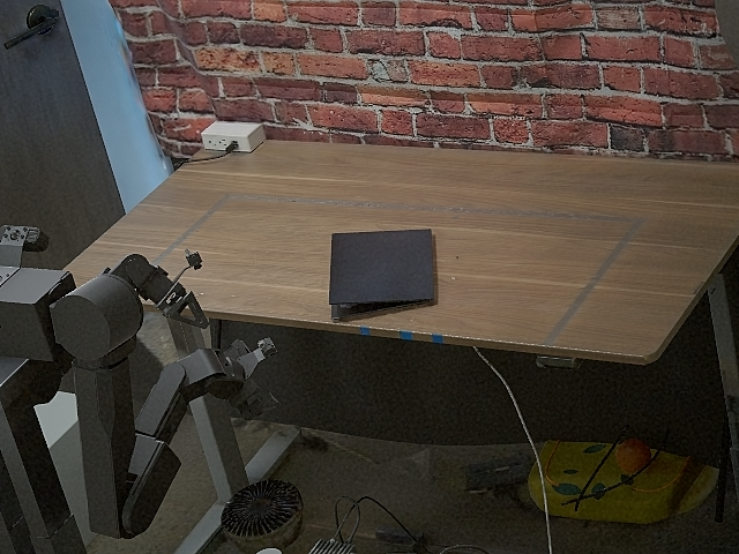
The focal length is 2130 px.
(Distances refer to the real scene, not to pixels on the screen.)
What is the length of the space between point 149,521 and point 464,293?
0.893 m

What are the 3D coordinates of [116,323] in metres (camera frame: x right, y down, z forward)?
(-0.426, 0.079, 3.572)

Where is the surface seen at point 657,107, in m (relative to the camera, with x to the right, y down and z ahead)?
(0.619, -0.363, 4.568)

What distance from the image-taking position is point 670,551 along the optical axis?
15.904 feet

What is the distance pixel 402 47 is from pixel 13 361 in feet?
4.927

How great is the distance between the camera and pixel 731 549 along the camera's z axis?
189.12 inches

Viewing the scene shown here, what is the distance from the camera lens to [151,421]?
3.796 meters

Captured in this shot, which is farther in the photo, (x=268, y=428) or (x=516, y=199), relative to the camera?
(x=268, y=428)

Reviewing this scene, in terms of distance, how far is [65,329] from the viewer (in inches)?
141.94

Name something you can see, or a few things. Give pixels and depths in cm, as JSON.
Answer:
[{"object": "white power outlet box", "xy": [229, 132], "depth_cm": 512.7}, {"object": "floor fan", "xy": [265, 528], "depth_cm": 517.5}, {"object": "closed laptop", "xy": [367, 268], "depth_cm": 441.0}]

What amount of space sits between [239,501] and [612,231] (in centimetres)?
134.4

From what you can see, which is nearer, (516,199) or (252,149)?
(516,199)

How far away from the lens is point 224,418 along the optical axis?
5265mm

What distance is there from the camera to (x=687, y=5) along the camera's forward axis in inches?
173.86

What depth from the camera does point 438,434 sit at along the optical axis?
5.392 m

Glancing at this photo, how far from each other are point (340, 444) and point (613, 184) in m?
1.291

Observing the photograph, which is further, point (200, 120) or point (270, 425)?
point (270, 425)

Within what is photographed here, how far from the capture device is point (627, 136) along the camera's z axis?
15.234 feet
